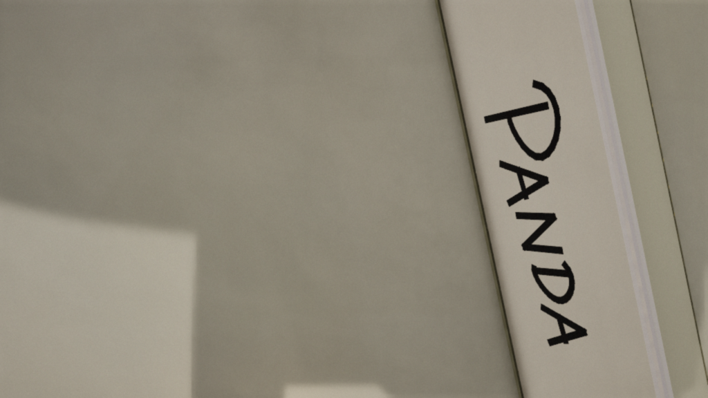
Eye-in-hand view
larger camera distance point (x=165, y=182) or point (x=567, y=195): point (x=165, y=182)
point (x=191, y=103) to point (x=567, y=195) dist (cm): 8.8
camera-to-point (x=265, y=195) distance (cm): 17.7
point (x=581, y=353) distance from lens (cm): 15.8
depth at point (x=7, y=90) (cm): 17.5
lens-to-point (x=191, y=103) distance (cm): 17.6
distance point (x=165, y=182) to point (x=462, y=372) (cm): 8.4
